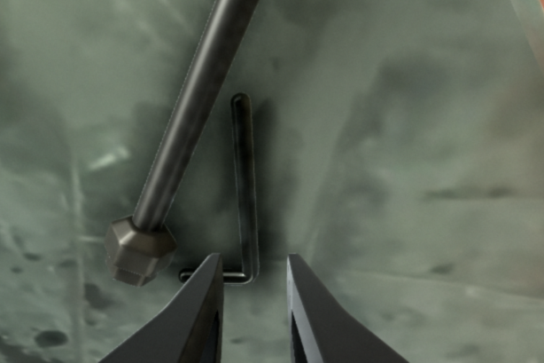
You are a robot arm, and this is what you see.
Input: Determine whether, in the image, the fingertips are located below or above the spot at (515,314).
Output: The fingertips appear above the spot at (515,314) in the image.
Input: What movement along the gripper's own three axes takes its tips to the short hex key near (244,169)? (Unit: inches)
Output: Travel 0.1 inches to the left, 0.9 inches up and 0.6 inches forward.
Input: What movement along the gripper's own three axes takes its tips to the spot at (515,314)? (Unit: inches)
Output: Travel 3.8 inches to the right, 1.5 inches down and 0.8 inches forward.
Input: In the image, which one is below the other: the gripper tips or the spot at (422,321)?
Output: In the image, the spot at (422,321) is below the gripper tips.
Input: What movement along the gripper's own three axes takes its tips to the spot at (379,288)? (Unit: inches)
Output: Travel 1.7 inches to the right, 1.1 inches down and 0.9 inches forward.
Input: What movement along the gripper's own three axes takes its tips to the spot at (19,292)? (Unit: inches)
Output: Travel 3.4 inches to the left, 1.3 inches down and 0.9 inches forward.
